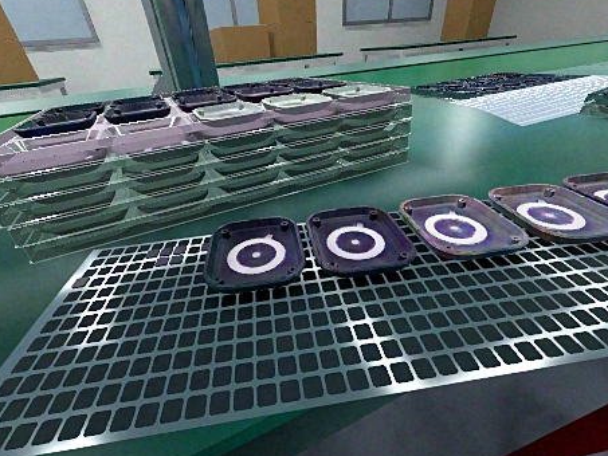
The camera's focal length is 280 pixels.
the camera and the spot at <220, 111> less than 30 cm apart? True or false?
true
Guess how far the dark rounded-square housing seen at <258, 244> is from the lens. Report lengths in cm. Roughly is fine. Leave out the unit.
12
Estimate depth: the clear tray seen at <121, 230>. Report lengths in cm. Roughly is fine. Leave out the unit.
13
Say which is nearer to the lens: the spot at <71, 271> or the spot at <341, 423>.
spot at <341, 423>
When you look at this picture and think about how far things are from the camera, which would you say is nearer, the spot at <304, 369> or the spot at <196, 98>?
spot at <304, 369>
